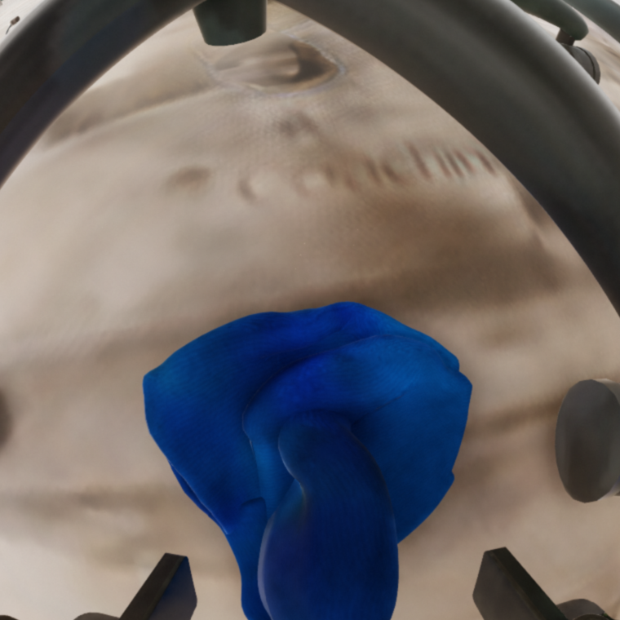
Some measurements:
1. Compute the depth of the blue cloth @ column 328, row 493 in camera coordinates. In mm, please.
82
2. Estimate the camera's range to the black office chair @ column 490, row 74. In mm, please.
67
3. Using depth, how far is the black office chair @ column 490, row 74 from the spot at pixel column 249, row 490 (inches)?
6.1
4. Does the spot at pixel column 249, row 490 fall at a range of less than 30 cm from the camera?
yep
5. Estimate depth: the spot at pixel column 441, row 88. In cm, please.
8.2
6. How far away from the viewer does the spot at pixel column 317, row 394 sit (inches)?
4.6
